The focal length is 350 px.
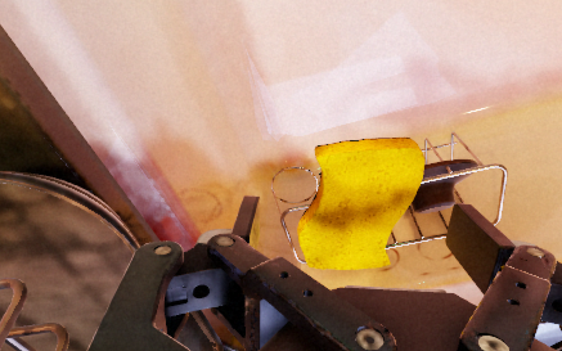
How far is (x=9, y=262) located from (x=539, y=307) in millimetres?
223

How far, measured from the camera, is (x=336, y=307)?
80 mm

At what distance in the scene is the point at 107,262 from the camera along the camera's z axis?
0.597 ft

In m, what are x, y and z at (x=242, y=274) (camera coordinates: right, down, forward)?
(-0.011, 0.028, 0.099)

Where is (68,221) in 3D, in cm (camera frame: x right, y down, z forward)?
(-9.8, 2.2, 16.4)

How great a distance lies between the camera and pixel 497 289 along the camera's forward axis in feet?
0.291

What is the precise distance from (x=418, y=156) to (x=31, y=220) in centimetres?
21.8

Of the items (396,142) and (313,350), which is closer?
(313,350)

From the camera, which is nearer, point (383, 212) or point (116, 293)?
point (116, 293)

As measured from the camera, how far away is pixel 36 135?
149 millimetres

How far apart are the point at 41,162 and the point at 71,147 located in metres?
0.013

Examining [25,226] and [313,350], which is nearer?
[313,350]

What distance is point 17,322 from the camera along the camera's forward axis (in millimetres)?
213

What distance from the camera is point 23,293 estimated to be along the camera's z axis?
11.9 cm

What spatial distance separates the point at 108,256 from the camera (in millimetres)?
179

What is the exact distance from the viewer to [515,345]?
0.072m

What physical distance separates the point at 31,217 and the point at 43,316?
0.086 meters
